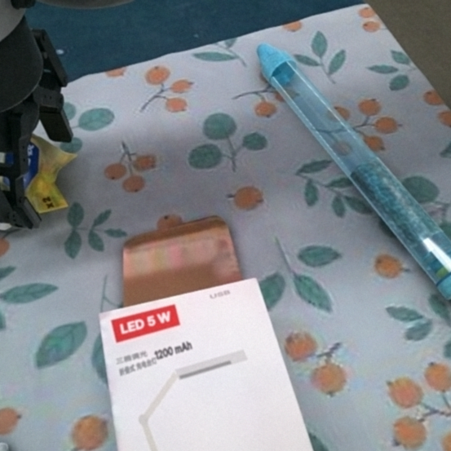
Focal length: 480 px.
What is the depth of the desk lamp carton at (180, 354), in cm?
27.9
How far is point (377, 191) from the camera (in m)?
0.395
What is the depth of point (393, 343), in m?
0.358
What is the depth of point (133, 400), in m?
0.272
